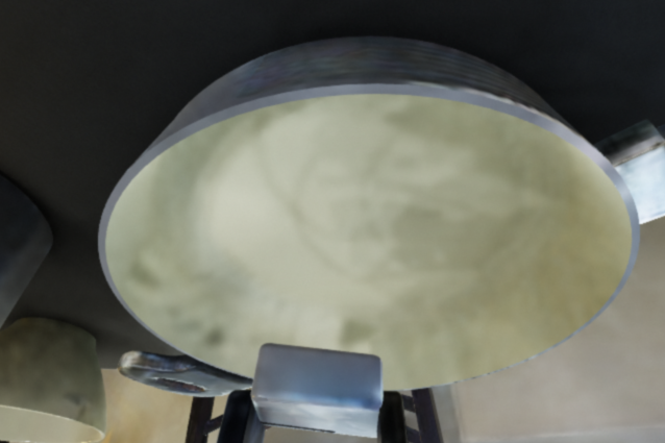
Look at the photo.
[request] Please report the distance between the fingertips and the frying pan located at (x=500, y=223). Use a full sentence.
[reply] The distance separating the frying pan from the fingertips is 19.1 cm.
